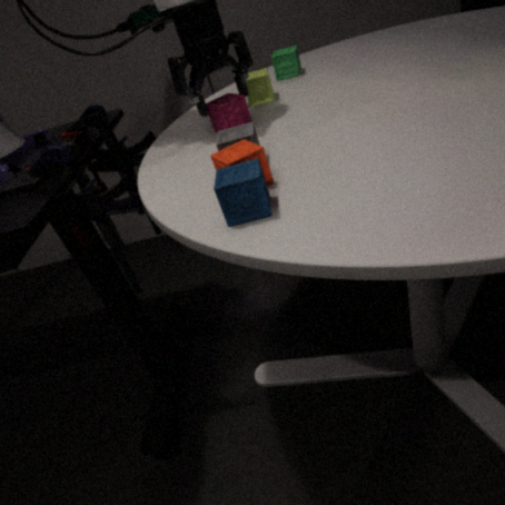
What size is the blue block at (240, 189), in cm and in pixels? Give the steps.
Actual size ≈ 7.4 cm
Endpoints: (233, 164), (250, 221)
Size in the image = √((250 − 233)² + (221 − 164)²) = 59 px
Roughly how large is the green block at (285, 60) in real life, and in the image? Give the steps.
Actual size ≈ 6.4 cm
Endpoints: (283, 49), (289, 77)
Size in the image = √((289 − 283)² + (77 − 49)²) = 29 px
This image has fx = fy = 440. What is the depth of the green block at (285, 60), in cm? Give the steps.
Distance from the camera = focal length × actual size ÷ size in the image = 440 × 6.4 ÷ 29 = 97.1 cm
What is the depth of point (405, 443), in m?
1.039
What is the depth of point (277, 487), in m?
1.031
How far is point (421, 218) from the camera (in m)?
0.442
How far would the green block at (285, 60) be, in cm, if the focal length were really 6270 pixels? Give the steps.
Distance from the camera = focal length × actual size ÷ size in the image = 6270 × 6.4 ÷ 29 = 1383.7 cm
